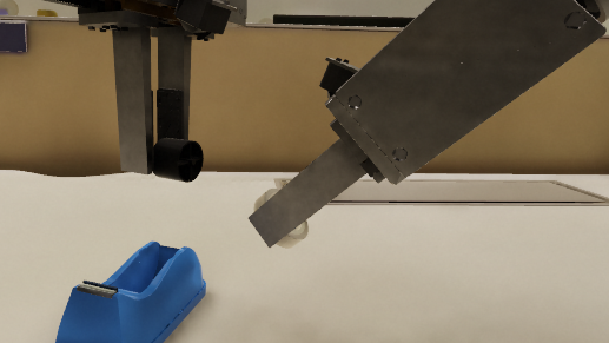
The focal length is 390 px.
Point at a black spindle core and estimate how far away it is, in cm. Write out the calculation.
Location: (179, 163)
Opposite edges: (154, 157), (202, 162)
Apparent span = √((202 - 154)² + (162 - 157)²) = 48 px
True span ≈ 3.2 cm
Depth = focal length · true span / apparent span = 390 · 3.2 / 48 = 26.0 cm
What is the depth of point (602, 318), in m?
0.28
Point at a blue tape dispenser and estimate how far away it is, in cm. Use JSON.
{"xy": [105, 337], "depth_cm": 21.6}
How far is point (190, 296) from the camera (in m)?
0.28
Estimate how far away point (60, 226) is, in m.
0.43
